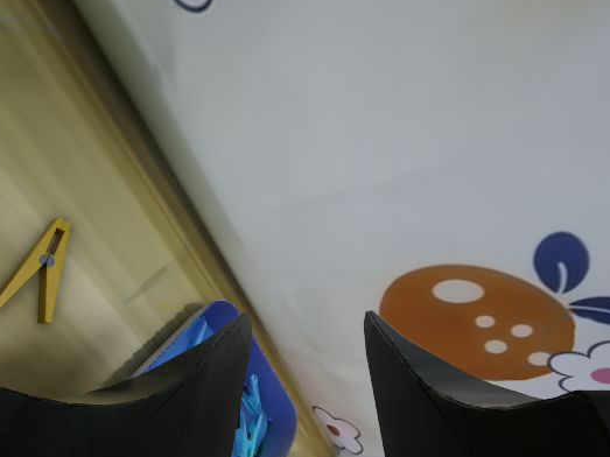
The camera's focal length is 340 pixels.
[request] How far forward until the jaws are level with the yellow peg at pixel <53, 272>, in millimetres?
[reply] around 61 millimetres
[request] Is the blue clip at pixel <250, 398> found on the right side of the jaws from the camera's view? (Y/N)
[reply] N
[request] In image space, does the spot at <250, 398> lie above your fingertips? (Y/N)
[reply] N
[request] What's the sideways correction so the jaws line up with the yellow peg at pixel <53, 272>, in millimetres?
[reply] left by 167 millimetres
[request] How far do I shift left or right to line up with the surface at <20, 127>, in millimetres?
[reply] left by 199 millimetres
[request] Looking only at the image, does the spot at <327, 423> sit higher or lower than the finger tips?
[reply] lower
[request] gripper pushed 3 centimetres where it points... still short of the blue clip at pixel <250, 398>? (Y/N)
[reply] Y
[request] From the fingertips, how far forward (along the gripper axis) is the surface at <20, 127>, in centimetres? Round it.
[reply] around 14 centimetres
